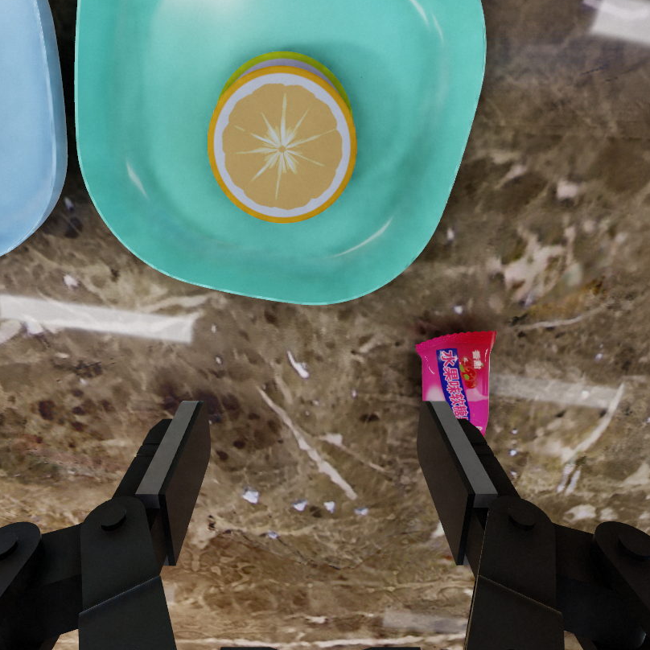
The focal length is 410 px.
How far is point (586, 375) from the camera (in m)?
0.20
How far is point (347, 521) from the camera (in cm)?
23.1
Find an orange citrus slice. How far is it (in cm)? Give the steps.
Location: (279, 171)
Edge pixels: (282, 65), (282, 223)
Apparent size = 223 − 65 = 158 px
Actual size ≈ 5.0 cm
Depth = focal length × actual size / apparent size = 410 × 5.0 / 158 = 13.0 cm
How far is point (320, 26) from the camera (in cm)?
14.7
